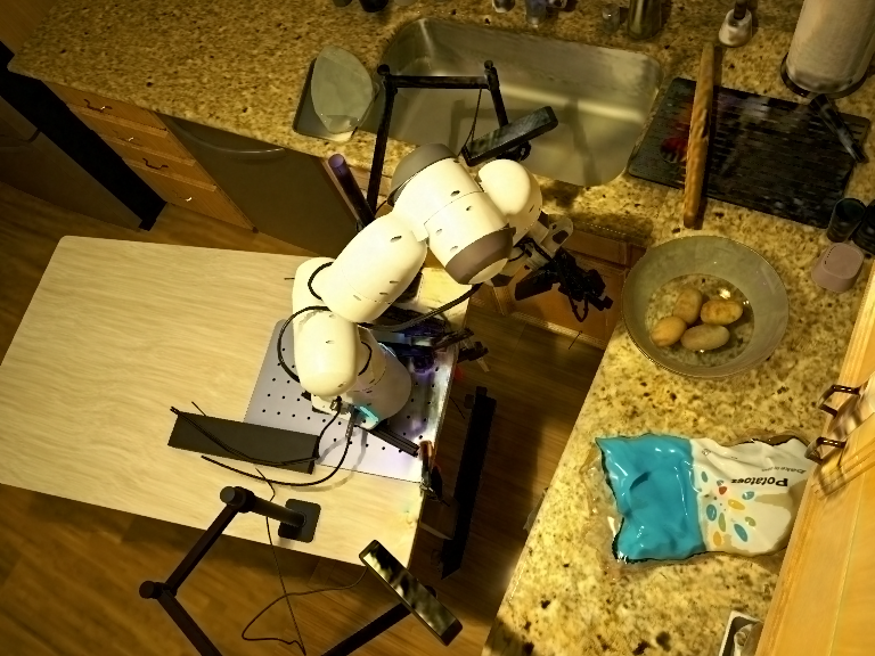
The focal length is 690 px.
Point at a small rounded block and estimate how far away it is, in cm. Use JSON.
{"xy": [842, 270], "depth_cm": 130.5}
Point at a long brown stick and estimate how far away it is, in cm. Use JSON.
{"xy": [689, 215], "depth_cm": 142.3}
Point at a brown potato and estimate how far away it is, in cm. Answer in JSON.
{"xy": [690, 312], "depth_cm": 133.3}
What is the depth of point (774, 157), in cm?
146.5
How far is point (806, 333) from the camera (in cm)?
131.7
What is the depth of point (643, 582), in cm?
121.1
